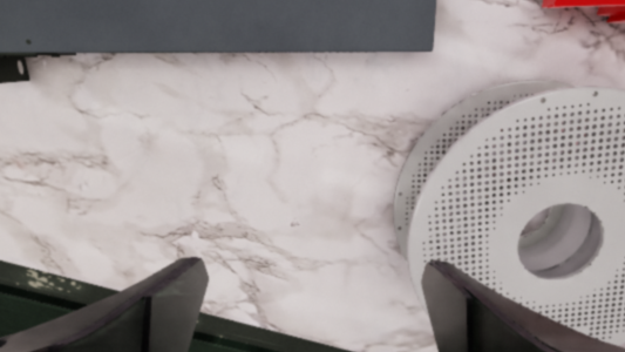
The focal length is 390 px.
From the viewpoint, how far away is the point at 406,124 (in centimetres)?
29.5

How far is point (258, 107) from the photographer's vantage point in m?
0.297

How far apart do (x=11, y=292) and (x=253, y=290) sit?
0.710 feet

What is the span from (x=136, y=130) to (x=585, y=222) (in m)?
0.343

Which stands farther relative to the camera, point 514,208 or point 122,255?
point 122,255

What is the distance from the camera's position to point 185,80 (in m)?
0.294

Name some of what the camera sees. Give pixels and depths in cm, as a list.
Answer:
- empty plastic spool [496,211]: 24.2 cm

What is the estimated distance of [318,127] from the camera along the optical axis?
11.76 inches

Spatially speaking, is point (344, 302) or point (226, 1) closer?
point (226, 1)

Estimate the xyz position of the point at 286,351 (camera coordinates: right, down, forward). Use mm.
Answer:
(-24, 169, 376)

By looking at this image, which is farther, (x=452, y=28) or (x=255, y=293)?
(x=255, y=293)

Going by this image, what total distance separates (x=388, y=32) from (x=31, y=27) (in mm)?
216

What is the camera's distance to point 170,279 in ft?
0.389

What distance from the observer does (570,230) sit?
0.950 ft

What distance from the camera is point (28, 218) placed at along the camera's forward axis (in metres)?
0.334

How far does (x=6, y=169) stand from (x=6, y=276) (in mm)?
109

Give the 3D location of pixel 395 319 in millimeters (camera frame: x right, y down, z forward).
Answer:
(76, 130, 347)

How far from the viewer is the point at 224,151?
30.8 cm
